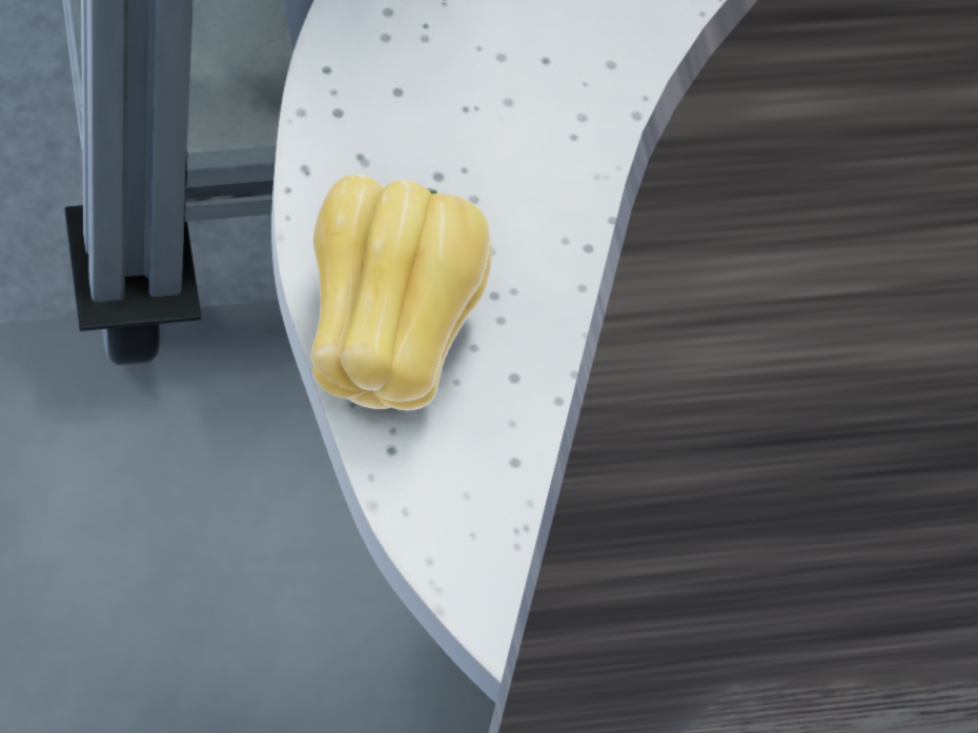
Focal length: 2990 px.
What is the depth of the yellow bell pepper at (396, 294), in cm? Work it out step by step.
Physical span ~ 6.2 cm
Endpoints: (383, 409), (410, 181)
Span in the image = sqrt((410 - 383)**2 + (409 - 181)**2) = 230 px
Distance from the camera = focal length * physical span / span in the image = 2990 * 6.2 / 230 = 80.6 cm
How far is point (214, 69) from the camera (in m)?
1.32
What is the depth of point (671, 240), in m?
0.48
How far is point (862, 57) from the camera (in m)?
0.45
